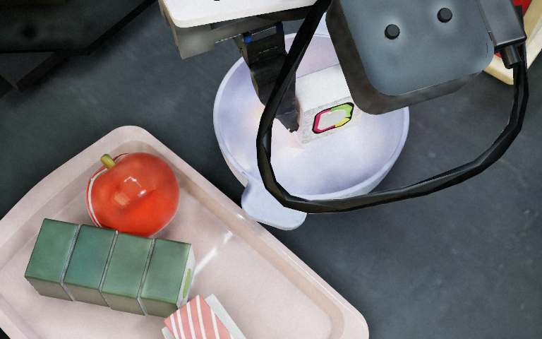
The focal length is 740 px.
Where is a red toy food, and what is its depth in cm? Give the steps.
Pixel: (123, 191)
Opposite edges: (91, 186), (179, 200)
Size in the image = sqrt((179 - 91)**2 + (200 - 186)**2) = 89 px
Physical size ~ 5.3 cm
Distance = focal length * physical size / size in the image = 740 * 5.3 / 89 = 44.1 cm
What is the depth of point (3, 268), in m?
0.460
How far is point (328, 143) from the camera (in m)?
0.503
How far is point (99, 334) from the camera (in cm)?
44.3
